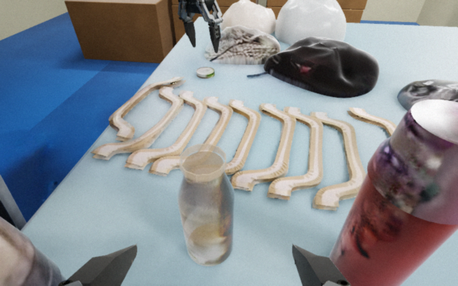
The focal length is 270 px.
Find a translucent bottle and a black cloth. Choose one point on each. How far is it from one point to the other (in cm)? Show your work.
Translucent bottle: pixel (203, 206), depth ≈ 26.7 cm
Black cloth: pixel (325, 57), depth ≈ 69.9 cm
Offset across the image ≈ 40.2 cm
Depth offset = 69.9 − 26.7 = 43.2 cm
Straight-line distance = √(offset across the image² + depth offset²) = √(40.2² + 43.2²) = 59.0 cm
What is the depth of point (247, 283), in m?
0.324
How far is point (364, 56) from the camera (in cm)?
73.2
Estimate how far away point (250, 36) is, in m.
0.867
